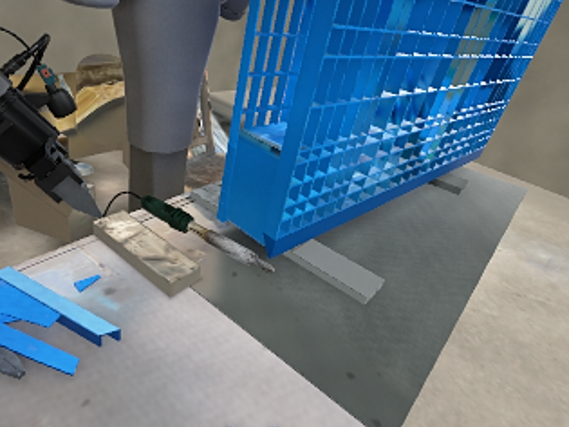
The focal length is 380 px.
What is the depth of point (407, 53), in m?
0.696
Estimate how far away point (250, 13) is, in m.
0.593
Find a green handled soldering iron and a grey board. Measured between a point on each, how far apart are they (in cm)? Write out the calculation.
Green handled soldering iron: pixel (177, 223), depth ≈ 75.2 cm
Grey board: pixel (353, 279), depth ≈ 70.3 cm
Offset across the image ≈ 34.2 cm
Depth offset = 75.2 - 70.3 = 4.9 cm
Distance = √(offset across the image² + depth offset²) = √(34.2² + 4.9²) = 34.5 cm
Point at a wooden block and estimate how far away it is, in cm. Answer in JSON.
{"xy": [123, 236], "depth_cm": 69.0}
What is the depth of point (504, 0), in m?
0.854
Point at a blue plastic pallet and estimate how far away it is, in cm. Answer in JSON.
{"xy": [378, 129], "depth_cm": 76.6}
